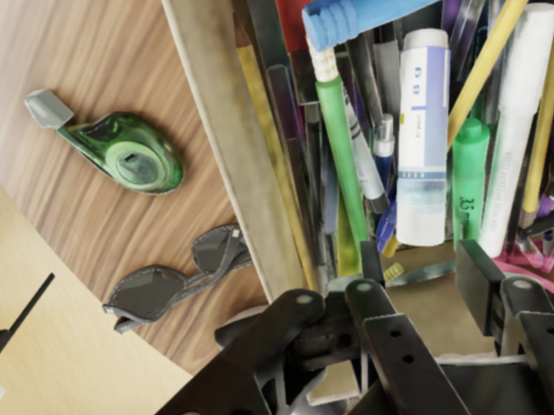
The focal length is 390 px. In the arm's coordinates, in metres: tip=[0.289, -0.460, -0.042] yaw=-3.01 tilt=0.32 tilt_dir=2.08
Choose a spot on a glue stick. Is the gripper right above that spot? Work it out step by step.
Glue stick: at (424, 106)
Going straight down, the gripper lands at: (401, 227)
Error right in the picture ≈ 0.012 m
Error up in the picture ≈ 0.052 m
Picture right, in the arm's axes = (cos(yaw), sin(yaw)) = (cos(-3.01), sin(-3.01)) = (-0.991, -0.131)
Picture up, in the arm's axes = (-sin(yaw), cos(yaw)) = (0.131, -0.991)
Move = error right · picture right + error up · picture up = 0.012 · (-0.991, -0.131) + 0.052 · (0.131, -0.991) = (-0.005, -0.053) m
Goal = tip + move = (0.289, -0.460) + (-0.005, -0.053) = (0.284, -0.513) m
Length of the move = √((-0.005)² + (-0.053)²) = 0.053 m
Lined up (within 0.02 m)? 0.053 ≥ 0.02, so no
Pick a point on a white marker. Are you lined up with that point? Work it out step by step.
White marker: at (530, 50)
Going straight down, the gripper lands at: (401, 227)
Error right in the picture ≈ 0.056 m
Error up in the picture ≈ 0.072 m
Picture right, in the arm's axes = (cos(yaw), sin(yaw)) = (cos(-3.01), sin(-3.01)) = (-0.991, -0.131)
Picture up, in the arm's axes = (-sin(yaw), cos(yaw)) = (0.131, -0.991)
Move = error right · picture right + error up · picture up = 0.056 · (-0.991, -0.131) + 0.072 · (0.131, -0.991) = (-0.046, -0.079) m
Goal = tip + move = (0.289, -0.460) + (-0.046, -0.079) = (0.243, -0.539) m
Length of the move = √((-0.046)² + (-0.079)²) = 0.091 m
Lined up (within 0.02 m)? 0.091 ≥ 0.02, so no
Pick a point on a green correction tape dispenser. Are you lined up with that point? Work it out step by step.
Green correction tape dispenser: at (145, 160)
Going straight down, the gripper lands at: (401, 227)
Error right in the picture ≈ -0.135 m
Error up in the picture ≈ 0.013 m
Picture right, in the arm's axes = (cos(yaw), sin(yaw)) = (cos(-3.01), sin(-3.01)) = (-0.991, -0.131)
Picture up, in the arm's axes = (-sin(yaw), cos(yaw)) = (0.131, -0.991)
Move = error right · picture right + error up · picture up = -0.135 · (-0.991, -0.131) + 0.013 · (0.131, -0.991) = (0.135, 0.005) m
Goal = tip + move = (0.289, -0.460) + (0.135, 0.005) = (0.424, -0.455) m
Length of the move = √(0.135² + 0.005²) = 0.135 m
Lined up (within 0.02 m)? 0.135 ≥ 0.02, so no
